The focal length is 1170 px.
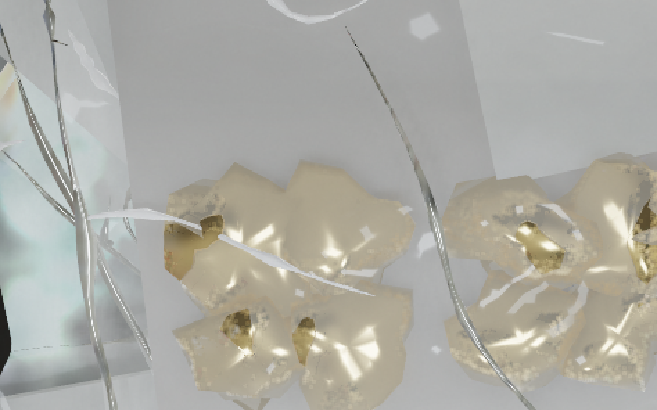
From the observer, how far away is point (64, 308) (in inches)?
4.00

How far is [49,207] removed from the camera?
0.323 ft

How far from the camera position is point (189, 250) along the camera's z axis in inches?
3.58

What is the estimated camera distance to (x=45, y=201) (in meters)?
0.098

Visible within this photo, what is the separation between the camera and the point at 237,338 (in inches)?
3.69

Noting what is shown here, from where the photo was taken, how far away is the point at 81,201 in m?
0.090
